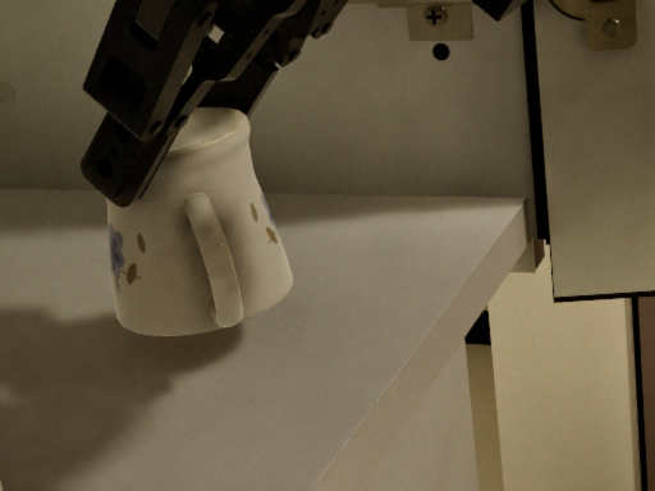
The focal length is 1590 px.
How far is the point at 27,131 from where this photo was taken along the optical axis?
751 mm

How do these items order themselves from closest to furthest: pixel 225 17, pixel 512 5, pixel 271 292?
pixel 512 5, pixel 225 17, pixel 271 292

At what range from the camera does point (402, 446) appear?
54.22 inches

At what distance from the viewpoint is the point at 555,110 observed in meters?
0.646

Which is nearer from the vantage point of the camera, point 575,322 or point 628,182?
point 628,182

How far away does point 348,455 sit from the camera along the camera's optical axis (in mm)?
485

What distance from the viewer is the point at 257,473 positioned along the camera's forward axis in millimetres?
472

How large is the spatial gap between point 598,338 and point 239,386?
188.6 cm

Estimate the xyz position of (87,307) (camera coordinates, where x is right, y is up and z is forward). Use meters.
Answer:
(-0.093, -0.024, 0.612)

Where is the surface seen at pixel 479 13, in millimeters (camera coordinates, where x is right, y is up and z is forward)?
(62, 95, 648)

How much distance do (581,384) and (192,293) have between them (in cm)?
192.9

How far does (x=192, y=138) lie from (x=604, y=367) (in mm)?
1914

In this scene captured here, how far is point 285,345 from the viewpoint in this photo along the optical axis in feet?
1.826

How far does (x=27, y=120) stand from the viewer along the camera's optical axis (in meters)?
0.749

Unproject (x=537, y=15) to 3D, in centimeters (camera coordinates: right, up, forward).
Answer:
(8.4, 9.2, 63.3)

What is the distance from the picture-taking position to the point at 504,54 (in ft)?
2.133

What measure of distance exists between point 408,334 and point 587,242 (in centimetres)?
14.2

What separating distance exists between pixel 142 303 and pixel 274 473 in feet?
0.313

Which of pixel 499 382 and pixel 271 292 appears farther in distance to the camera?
pixel 499 382

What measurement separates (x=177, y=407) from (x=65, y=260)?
0.163m

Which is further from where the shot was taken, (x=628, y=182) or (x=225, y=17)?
(x=628, y=182)

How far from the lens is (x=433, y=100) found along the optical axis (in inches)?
26.36

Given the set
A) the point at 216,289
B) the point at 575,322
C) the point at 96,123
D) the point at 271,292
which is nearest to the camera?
the point at 216,289
